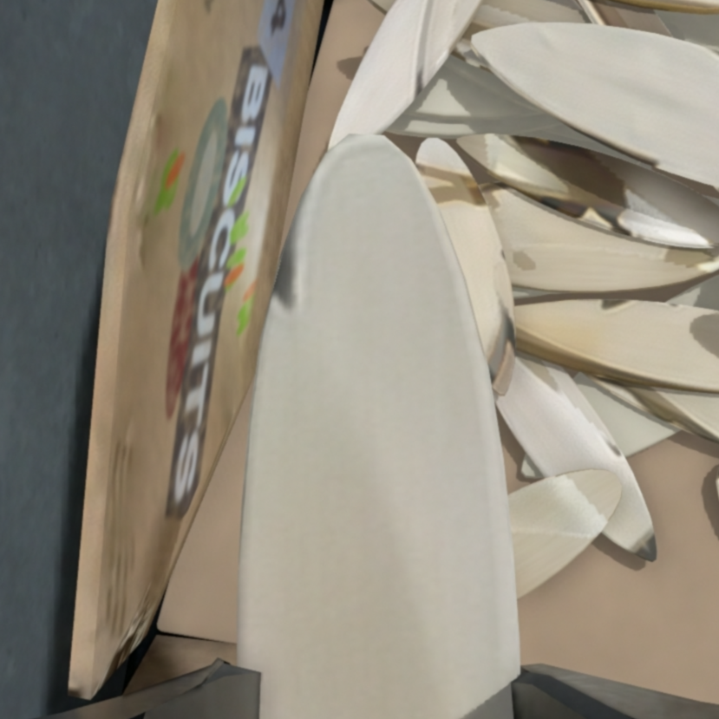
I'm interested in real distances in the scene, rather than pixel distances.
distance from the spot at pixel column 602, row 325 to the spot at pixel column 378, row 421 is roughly 17.8cm
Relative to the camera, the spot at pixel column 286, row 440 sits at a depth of 10.4cm.
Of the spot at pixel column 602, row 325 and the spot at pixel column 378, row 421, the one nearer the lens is the spot at pixel column 378, row 421.
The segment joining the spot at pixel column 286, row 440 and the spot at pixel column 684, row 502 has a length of 18.6cm.
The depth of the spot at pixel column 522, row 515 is 25.7cm.
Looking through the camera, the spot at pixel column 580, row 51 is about 26.1cm away.
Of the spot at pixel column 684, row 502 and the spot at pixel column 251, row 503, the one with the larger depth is the spot at pixel column 684, row 502.
